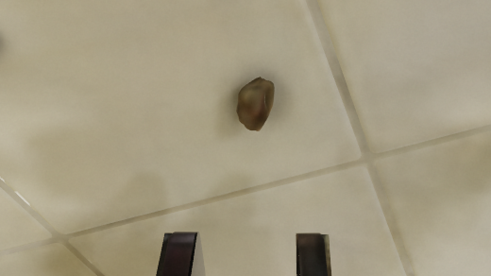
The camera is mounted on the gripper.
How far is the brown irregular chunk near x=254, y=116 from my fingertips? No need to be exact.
Distance is 0.04 m.
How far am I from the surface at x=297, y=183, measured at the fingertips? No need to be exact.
That's about 0.05 m.
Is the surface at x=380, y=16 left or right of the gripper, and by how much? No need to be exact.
About 0.03 m to the right, I think.
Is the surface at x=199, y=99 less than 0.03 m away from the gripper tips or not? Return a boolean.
false
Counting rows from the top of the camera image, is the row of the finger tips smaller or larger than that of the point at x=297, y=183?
The row number is larger for the finger tips.
